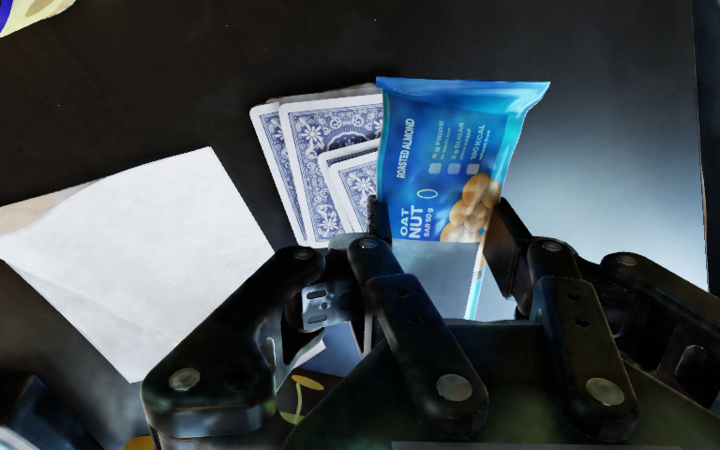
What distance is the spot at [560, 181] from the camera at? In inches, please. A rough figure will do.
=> roughly 10 in
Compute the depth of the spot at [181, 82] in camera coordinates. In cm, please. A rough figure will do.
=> roughly 22 cm
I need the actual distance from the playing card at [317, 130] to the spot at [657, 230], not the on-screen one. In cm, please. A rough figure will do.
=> roughly 21 cm
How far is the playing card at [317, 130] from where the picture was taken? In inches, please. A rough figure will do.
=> roughly 9 in
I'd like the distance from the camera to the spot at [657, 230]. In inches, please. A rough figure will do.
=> roughly 11 in
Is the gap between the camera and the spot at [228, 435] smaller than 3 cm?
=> no
